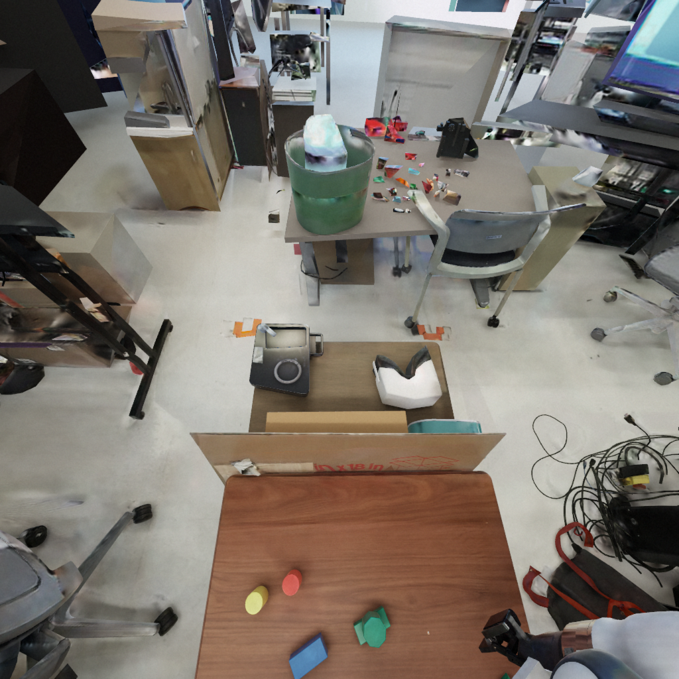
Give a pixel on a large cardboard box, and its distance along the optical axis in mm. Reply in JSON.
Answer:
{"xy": [223, 446], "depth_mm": 603}

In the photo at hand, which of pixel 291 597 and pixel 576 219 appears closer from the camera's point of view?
pixel 291 597

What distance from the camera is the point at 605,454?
1.439 meters

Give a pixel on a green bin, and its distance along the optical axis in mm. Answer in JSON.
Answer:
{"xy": [331, 168], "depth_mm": 1189}

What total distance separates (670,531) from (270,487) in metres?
1.452

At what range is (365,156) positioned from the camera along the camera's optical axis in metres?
1.264

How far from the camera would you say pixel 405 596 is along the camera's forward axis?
1.885 ft

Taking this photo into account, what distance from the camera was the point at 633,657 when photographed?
0.314 metres

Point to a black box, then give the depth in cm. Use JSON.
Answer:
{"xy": [271, 370], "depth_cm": 90.7}

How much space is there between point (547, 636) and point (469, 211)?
1.131 m

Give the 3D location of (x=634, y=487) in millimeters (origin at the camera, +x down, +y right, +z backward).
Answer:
(664, 1321, -1353)

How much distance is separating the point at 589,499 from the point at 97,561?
199.3 cm

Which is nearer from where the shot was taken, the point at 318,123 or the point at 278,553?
the point at 278,553

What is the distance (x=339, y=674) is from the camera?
1.702ft

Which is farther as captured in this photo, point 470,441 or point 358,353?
point 358,353

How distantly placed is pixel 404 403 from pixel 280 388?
363 millimetres

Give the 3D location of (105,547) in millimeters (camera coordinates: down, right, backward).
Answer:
(760, -855, -1104)

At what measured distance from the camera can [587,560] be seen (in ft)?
3.859

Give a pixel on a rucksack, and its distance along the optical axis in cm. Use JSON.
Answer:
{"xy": [591, 587], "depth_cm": 110.8}

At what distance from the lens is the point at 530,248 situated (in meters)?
1.410

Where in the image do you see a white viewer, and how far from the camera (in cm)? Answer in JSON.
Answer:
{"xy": [395, 394], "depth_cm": 83.1}

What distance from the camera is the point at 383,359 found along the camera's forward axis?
2.882 feet

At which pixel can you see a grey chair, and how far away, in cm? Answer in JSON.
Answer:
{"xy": [466, 237], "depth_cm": 133.1}
